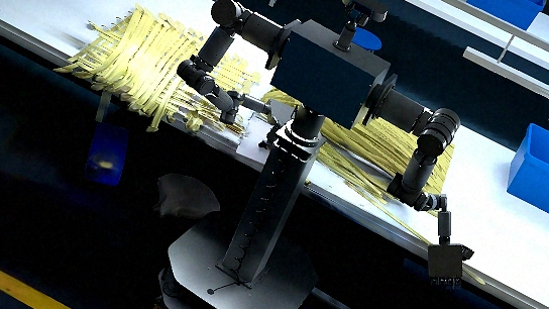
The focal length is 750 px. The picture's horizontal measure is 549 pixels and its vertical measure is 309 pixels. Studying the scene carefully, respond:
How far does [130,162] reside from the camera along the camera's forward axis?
376.7cm

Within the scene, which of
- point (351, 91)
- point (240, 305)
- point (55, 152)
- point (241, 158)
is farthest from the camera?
point (55, 152)

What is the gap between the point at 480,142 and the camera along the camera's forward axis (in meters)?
3.93

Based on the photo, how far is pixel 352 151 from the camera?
337.0 cm

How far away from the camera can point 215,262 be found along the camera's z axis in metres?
3.03

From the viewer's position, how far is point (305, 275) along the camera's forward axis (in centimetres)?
316.0

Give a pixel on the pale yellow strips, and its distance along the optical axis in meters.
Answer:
[137, 105], 3.099 meters

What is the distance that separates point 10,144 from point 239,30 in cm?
176.7

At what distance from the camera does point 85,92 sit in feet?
14.59

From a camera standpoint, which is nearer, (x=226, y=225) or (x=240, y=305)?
(x=240, y=305)

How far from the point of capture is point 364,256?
3814mm

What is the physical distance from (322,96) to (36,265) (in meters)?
1.55

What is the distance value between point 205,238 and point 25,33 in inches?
46.28

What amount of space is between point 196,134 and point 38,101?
1477 mm

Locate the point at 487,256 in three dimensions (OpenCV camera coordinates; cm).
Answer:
(87.6, 42.0, 307.9)

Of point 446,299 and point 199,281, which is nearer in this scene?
point 199,281

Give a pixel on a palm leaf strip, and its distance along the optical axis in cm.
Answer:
(331,168), 318.2 cm

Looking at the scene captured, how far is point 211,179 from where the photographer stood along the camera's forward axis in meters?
3.89

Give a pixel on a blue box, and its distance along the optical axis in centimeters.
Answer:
(114, 151), 360.2 centimeters

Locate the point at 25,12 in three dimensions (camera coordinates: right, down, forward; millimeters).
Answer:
(-1116, -636, 3362)
